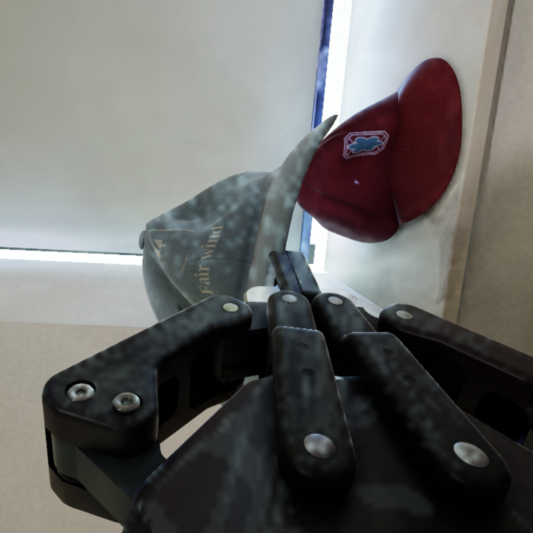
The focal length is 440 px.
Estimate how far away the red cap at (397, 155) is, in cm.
51.4
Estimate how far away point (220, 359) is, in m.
0.12
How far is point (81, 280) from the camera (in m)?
0.66
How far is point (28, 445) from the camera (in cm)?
48.4
